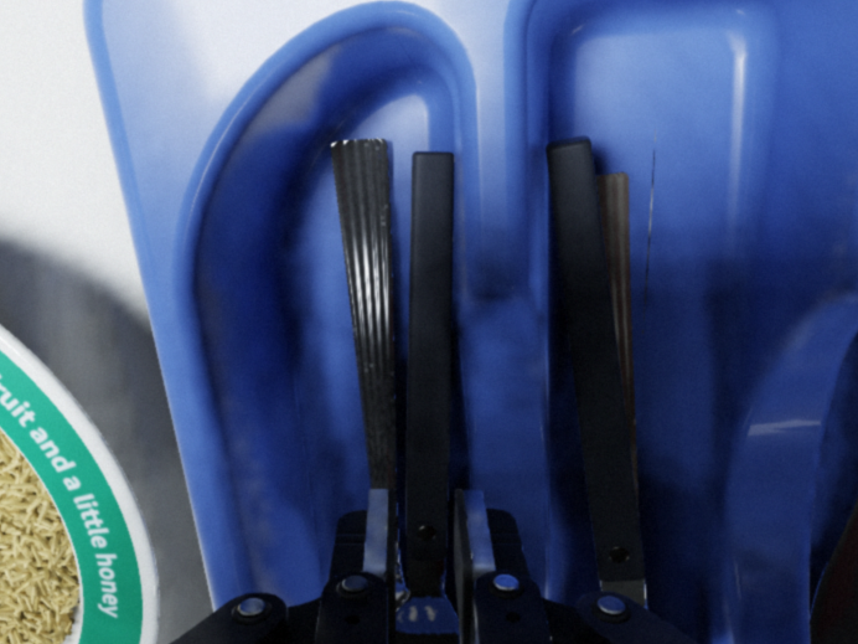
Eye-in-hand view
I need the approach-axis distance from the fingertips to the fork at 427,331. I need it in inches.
0.6 in
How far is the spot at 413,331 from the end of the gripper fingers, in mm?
48 mm
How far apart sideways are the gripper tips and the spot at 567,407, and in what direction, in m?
0.038 m to the right
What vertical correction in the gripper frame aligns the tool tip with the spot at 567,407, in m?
0.023 m up
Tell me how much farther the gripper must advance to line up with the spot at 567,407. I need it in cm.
2.1 cm
